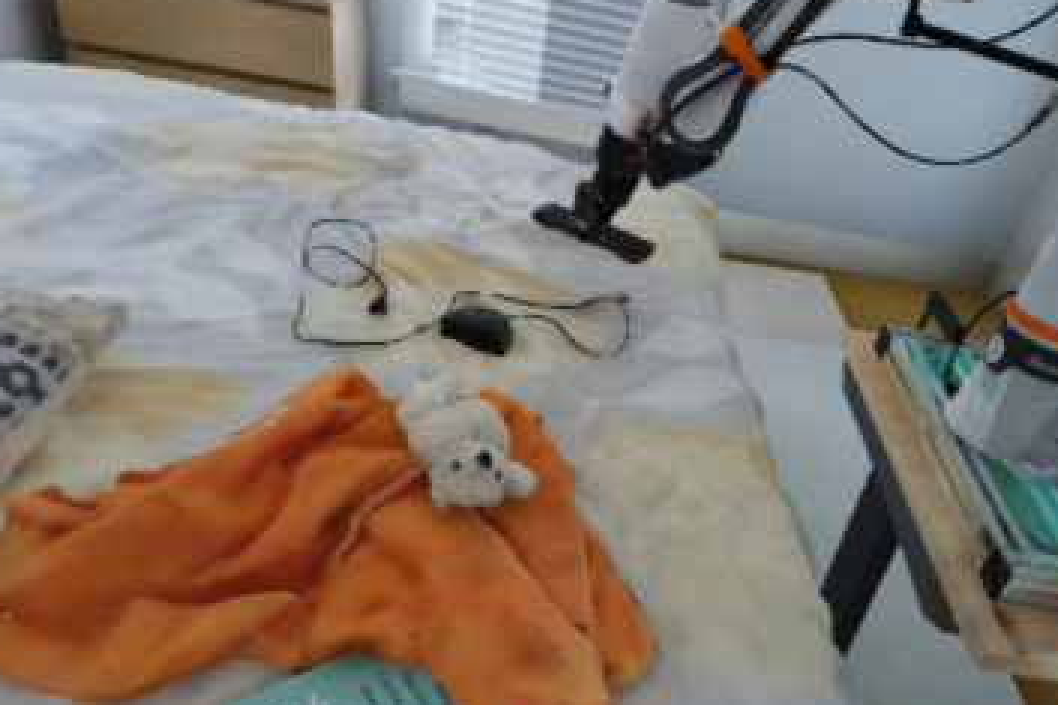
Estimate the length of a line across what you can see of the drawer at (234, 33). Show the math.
Actual size ≈ 80.1 cm
Edges: (57, 1), (335, 52)
Size in the image = √((335 - 57)² + (52 - 1)²) = 283 px
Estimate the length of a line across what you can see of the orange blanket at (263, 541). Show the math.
Actual size ≈ 52.4 cm
Edges: (3, 501), (637, 600)
Size in the image = √((637 - 3)² + (600 - 501)²) = 642 px
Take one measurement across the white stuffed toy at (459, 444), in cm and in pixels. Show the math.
Actual size ≈ 9.0 cm
Edges: (419, 463), (506, 423)
Size in the image = √((506 - 419)² + (463 - 423)²) = 96 px
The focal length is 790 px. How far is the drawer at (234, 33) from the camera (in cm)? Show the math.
Distance = focal length · actual size / size in the image = 790 · 80.1 / 283 = 223.6 cm
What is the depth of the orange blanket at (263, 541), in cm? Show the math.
Distance = focal length · actual size / size in the image = 790 · 52.4 / 642 = 64.5 cm
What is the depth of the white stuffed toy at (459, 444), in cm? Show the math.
Distance = focal length · actual size / size in the image = 790 · 9.0 / 96 = 74.1 cm
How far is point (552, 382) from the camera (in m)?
1.003
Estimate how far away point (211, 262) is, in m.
1.143
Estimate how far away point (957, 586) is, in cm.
79.6
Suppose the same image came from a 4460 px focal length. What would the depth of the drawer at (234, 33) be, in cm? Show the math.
Distance = focal length · actual size / size in the image = 4460 · 80.1 / 283 = 1262.4 cm
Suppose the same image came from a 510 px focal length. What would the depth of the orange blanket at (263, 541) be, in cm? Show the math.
Distance = focal length · actual size / size in the image = 510 · 52.4 / 642 = 41.6 cm
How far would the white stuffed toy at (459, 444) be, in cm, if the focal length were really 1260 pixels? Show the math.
Distance = focal length · actual size / size in the image = 1260 · 9.0 / 96 = 118.1 cm
